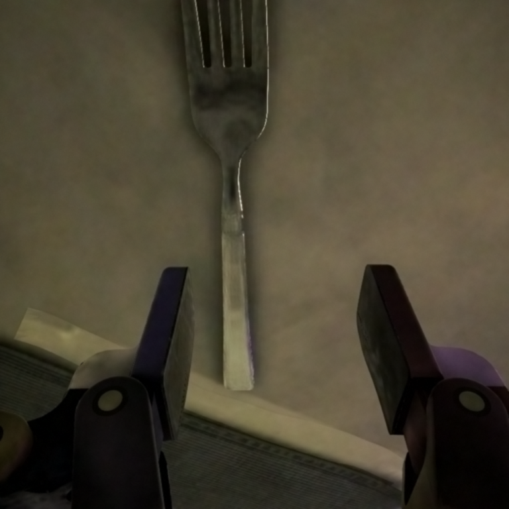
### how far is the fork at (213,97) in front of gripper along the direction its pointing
0.048 meters.

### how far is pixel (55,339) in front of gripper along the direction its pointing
0.049 meters.

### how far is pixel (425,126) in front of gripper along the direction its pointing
0.050 meters.

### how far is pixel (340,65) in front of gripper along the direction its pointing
0.049 meters.

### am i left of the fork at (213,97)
No.

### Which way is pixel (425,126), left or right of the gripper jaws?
Right.

